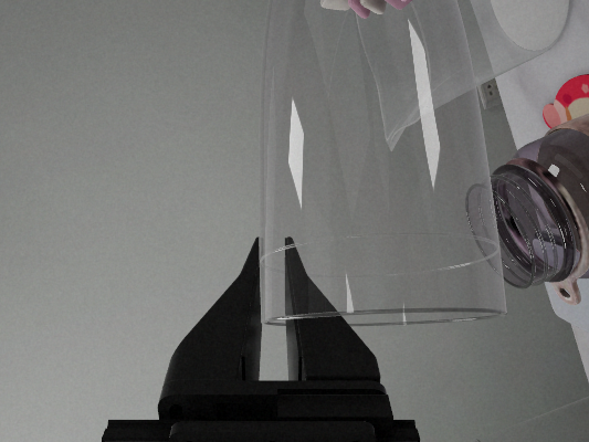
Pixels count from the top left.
Tell me how far into the scene the spot at pixel (63, 225) sits, measured from the camera. Tell me briefly.
Answer: Roughly 4.0 feet from the viewpoint.
is the camera less than 1 foot away from the clear cup near (402, 74)
Yes or no?
Answer: Yes.
So is the spot at pixel (16, 389) further from the camera than 3.1 feet, would you say? Yes or no?
Answer: Yes.
Straight-line distance, the spot at pixel (144, 212) to the clear cup near (402, 74)? Tell me briefly.
Answer: Somewhere around 3.8 feet.
If I'm looking through this camera, how far away is the spot at pixel (570, 71)? Tell me briefly.
Answer: Approximately 1.6 feet.
Can you tell how far the spot at pixel (176, 97) is from the camera? Tell me briefly.
Answer: About 4.0 feet.
